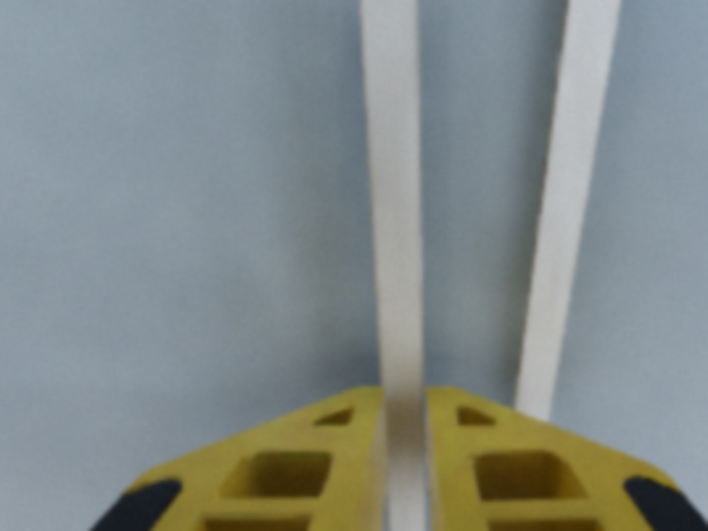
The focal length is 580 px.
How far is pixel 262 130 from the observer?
7.7 centimetres

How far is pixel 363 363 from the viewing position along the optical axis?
0.100 m

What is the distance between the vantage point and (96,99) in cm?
7.6

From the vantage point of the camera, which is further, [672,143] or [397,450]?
[397,450]

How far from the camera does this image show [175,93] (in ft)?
0.246

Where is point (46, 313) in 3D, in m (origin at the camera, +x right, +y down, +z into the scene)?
(-0.047, 0.006, 0.097)

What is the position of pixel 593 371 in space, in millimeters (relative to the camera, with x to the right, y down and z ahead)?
(42, 17, 98)

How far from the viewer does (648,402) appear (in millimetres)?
102

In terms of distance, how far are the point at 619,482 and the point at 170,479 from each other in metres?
0.049

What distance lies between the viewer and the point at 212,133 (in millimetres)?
78

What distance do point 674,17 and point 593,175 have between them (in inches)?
0.91

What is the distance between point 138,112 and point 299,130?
0.021 m

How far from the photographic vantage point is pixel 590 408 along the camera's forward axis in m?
0.103

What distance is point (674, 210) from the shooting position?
0.080m

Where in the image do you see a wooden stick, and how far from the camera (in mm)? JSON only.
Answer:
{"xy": [397, 194], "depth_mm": 73}

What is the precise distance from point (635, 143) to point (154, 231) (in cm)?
7.0
